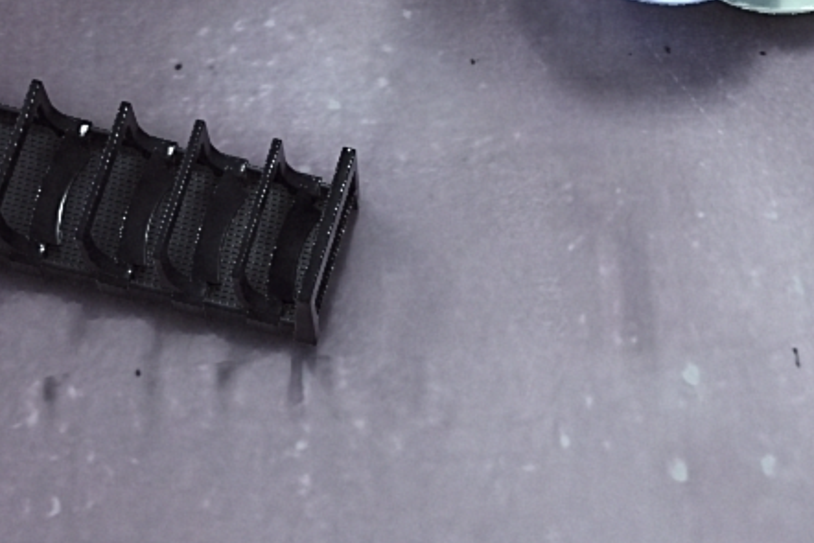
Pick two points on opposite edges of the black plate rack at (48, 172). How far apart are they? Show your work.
Real size ≈ 11.6 cm
Opposite edges: (18, 271), (58, 110)
Size in pixels = √((58 - 18)² + (271 - 110)²) = 166 px
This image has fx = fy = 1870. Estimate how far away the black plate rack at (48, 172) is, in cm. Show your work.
Depth = focal length × real size / size in pixels = 1870 × 11.6 / 166 = 130.7 cm
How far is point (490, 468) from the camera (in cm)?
127.5
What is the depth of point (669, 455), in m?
1.289
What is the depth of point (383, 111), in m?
1.356
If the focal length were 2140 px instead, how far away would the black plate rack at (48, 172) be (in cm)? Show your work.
Depth = focal length × real size / size in pixels = 2140 × 11.6 / 166 = 149.5 cm
